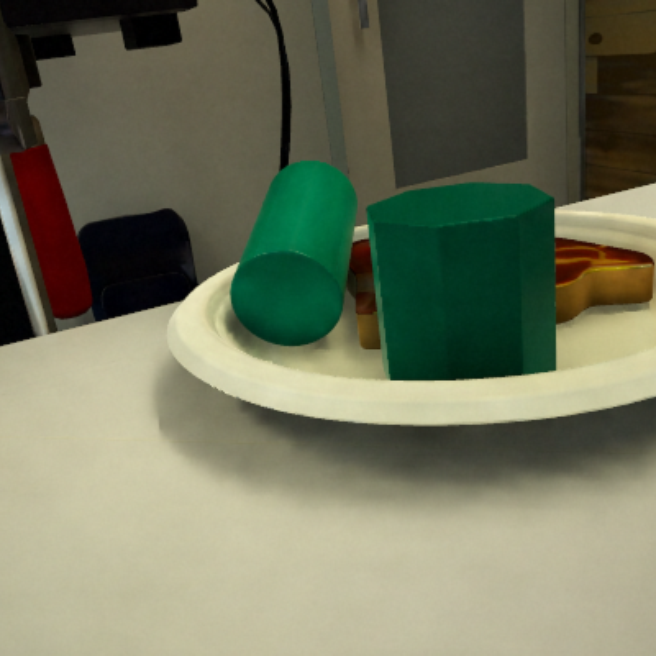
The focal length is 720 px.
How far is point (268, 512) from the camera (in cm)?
13.2
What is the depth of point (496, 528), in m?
0.12
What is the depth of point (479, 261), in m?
0.14
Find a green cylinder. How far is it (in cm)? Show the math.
Location: (302, 227)
Edges: (246, 245), (349, 260)
Apparent size = √((349 - 246)² + (260 - 245)²) = 104 px
Real size ≈ 2.8 cm
Distance = focal length · real size / apparent size = 720 · 2.8 / 104 = 19.4 cm
